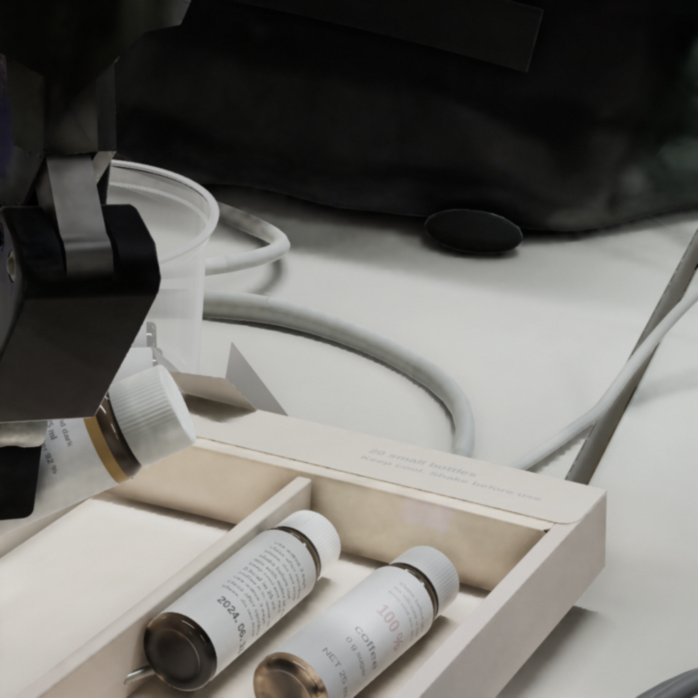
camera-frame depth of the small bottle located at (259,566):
53.1 centimeters
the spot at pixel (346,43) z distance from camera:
84.0 centimeters
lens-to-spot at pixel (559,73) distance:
83.1 centimeters
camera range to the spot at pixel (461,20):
81.6 centimeters
